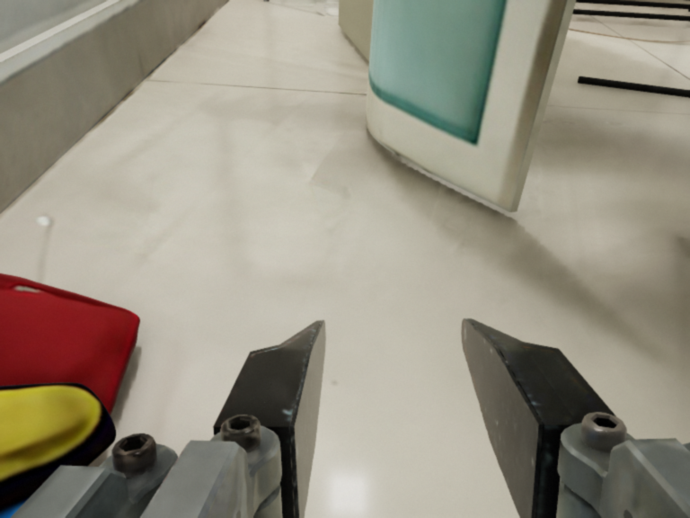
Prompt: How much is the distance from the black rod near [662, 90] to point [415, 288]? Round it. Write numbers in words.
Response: sixty-four centimetres

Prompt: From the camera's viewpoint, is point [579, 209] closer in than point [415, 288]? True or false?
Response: false

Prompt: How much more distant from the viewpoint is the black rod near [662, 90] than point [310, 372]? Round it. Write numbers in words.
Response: sixty-eight centimetres

